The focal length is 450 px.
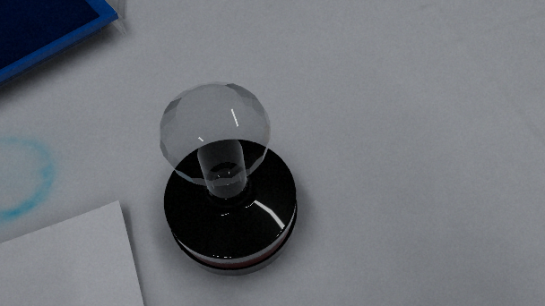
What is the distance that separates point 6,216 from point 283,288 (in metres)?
0.126

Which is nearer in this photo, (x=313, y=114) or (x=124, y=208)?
(x=124, y=208)

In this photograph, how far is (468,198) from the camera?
197mm

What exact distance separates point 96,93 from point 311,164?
4.63 inches

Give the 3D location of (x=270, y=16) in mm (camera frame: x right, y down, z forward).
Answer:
(-1, -78, 259)

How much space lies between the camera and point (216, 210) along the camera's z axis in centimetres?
16.8

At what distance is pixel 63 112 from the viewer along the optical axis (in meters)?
0.227

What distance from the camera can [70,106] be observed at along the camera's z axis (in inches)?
8.99

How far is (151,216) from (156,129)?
0.152 ft

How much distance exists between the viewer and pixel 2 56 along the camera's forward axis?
229 millimetres

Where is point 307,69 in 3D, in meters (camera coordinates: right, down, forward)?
(0.018, -0.044, 0.238)

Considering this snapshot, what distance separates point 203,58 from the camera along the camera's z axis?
244 mm

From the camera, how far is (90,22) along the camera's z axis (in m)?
0.238

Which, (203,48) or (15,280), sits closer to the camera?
(15,280)

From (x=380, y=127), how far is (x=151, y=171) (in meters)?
0.110

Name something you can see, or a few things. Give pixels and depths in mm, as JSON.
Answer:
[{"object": "clear handled stamp", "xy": [212, 204], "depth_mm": 168}]

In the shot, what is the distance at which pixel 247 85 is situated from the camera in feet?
0.765

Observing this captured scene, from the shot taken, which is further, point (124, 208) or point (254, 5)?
point (254, 5)
